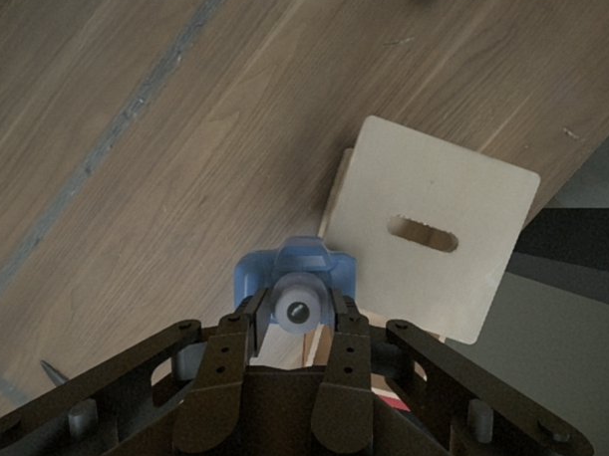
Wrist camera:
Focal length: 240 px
Input: Checking: how far is the wooden box near (x=454, y=205) from my camera right now? [cm] Tell me briefly.
Output: About 18.8 centimeters from the camera.
Input: What's the camera's distance to the spot at pixel (x=132, y=188)? [cm] Answer in a sentence.
Output: It's about 30.4 centimeters away.
Input: What's the camera's distance to the spot at pixel (x=118, y=255)? [cm] Answer in a sentence.
Output: I'd say 31.2 centimeters.
Input: Does the spot at pixel (x=554, y=313) lie beyond 280 centimeters of the camera? Reply YES or NO.
Output: NO
Input: distance from camera to the spot at pixel (x=537, y=305)? [cm] Tell me briefly.
Output: 118.2 centimeters or so.
Input: Guess how far the spot at pixel (x=395, y=162) is from the lens. [cm] Tell me briefly.
Output: 18.6 centimeters, roughly.
Input: Estimate the distance from the camera to the spot at pixel (x=75, y=44). [cm] Answer in a sentence.
Output: The depth is 29.2 centimeters.
